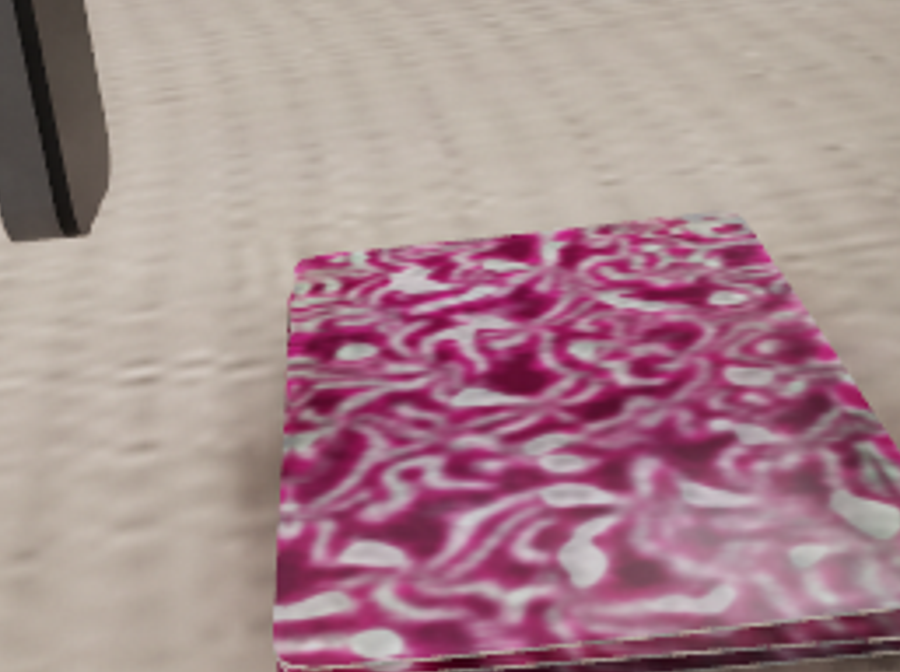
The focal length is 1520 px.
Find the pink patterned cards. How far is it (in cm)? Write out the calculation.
Pixel: (607, 488)
Endpoints: (280, 469), (868, 404)
Apparent size = sqrt((868 - 280)**2 + (469 - 404)**2) = 592 px
Physical size ~ 5.8 cm
Depth = focal length * physical size / apparent size = 1520 * 5.8 / 592 = 14.9 cm
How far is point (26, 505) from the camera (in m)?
0.161
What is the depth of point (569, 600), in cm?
12.8
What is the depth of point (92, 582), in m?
0.147
